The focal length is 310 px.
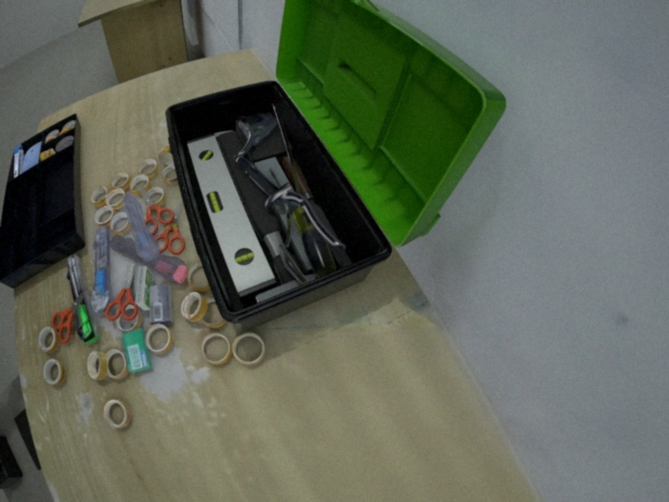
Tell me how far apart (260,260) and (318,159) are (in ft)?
0.536

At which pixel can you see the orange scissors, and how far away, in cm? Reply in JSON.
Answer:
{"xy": [172, 228], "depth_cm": 41.2}

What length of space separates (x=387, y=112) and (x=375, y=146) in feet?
0.170

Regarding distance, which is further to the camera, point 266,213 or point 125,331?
point 266,213

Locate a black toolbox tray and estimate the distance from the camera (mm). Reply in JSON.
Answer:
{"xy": [57, 201], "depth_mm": 404}

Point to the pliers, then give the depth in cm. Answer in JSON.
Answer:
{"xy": [276, 195], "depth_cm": 40.3}

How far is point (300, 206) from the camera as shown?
1.324 ft

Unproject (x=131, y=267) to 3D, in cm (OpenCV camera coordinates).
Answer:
(-28.2, 2.4, 37.5)

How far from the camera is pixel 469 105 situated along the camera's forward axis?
0.229m

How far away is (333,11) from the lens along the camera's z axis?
0.332 m

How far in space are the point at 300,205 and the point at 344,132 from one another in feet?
0.407

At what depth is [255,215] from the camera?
0.417 metres

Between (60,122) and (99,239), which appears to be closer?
(99,239)

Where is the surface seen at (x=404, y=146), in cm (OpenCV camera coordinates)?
(7.9, -11.7, 33.6)

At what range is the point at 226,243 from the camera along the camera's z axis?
0.391 meters

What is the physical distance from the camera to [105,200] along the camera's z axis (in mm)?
409

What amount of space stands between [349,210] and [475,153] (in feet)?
0.621

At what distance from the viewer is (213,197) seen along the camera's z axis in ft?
1.391

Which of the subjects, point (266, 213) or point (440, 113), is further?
point (266, 213)

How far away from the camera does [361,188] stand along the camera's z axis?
0.380m

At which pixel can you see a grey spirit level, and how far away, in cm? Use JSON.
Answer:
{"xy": [239, 249], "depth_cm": 38.9}
